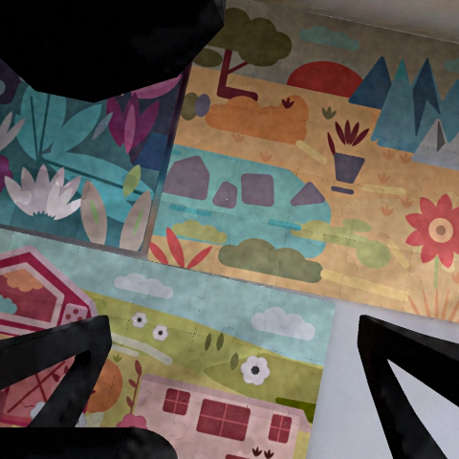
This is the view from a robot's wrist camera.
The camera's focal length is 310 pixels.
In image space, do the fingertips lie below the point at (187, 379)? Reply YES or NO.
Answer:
NO
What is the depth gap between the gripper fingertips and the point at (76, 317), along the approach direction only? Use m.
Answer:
0.099 m
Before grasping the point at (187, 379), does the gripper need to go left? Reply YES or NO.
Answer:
YES
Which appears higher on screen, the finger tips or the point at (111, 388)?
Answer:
The finger tips
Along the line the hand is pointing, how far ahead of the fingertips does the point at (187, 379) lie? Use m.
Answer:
0.085 m
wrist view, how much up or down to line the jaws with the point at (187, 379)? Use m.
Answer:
Down by 0.099 m
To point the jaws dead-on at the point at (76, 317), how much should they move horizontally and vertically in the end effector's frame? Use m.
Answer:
Left by 0.130 m and down by 0.055 m
